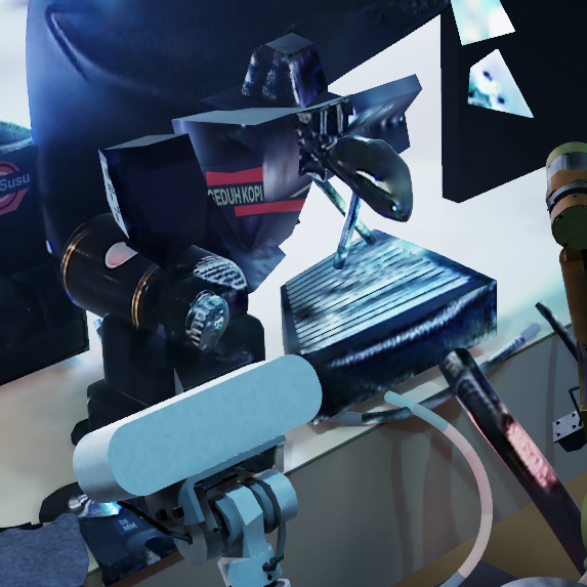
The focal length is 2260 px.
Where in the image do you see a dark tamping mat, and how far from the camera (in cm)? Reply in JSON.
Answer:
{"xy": [130, 551], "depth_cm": 211.2}

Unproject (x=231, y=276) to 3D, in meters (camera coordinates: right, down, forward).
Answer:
(-0.061, -0.017, 2.200)

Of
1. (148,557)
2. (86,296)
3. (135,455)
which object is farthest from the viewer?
(86,296)

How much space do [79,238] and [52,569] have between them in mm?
361

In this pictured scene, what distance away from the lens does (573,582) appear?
1.456 meters

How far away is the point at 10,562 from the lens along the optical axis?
209.8 centimetres

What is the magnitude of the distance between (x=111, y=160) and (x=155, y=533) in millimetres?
355

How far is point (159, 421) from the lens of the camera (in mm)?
1281

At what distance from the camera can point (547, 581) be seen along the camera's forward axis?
146.3cm

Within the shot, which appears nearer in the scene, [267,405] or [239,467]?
[267,405]

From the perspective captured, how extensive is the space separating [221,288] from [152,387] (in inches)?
4.70

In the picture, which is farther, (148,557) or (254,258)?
(254,258)

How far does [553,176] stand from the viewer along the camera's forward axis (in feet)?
6.099

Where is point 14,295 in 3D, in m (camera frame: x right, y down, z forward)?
(-0.301, 0.002, 2.436)

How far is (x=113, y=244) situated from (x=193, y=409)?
965 millimetres

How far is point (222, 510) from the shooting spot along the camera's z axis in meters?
1.302

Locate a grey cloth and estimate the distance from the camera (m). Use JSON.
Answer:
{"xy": [53, 556], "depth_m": 2.110}

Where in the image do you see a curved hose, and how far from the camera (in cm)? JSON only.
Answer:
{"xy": [486, 486], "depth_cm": 236.8}

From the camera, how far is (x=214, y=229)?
2.244m

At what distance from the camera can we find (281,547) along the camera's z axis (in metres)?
1.316
